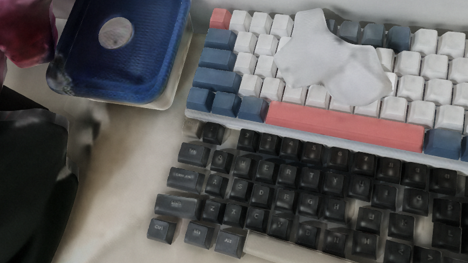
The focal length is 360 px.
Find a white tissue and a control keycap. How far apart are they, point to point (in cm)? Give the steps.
White tissue: at (323, 63), depth ≈ 28.2 cm
Control keycap: at (159, 232), depth ≈ 29.4 cm
Difference across the image ≈ 19.0 cm
Depth difference = 29.4 - 28.2 = 1.2 cm
Straight-line distance = √(difference across the image² + depth difference²) = √(19.0² + 1.2²) = 19.0 cm
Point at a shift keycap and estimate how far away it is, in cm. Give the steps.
Pixel: (186, 206)
Opposite edges: (155, 203), (201, 210)
Size in pixels = √((201 - 155)² + (210 - 203)²) = 47 px
Real size ≈ 4.0 cm
Depth = focal length · real size / size in pixels = 360 · 4.0 / 47 = 30.6 cm
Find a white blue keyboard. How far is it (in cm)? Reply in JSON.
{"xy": [439, 102], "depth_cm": 26.5}
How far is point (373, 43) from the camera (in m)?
0.29
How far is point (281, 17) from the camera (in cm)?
30.9
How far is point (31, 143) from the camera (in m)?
0.27
